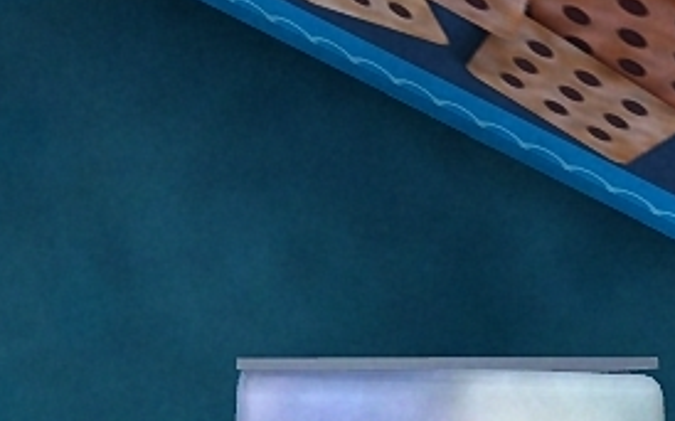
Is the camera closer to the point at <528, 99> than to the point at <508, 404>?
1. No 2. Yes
1

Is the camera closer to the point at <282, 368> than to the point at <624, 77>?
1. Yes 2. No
1

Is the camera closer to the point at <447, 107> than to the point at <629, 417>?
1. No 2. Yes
1

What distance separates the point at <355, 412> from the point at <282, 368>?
0.008 m.

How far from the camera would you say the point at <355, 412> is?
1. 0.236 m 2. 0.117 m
2

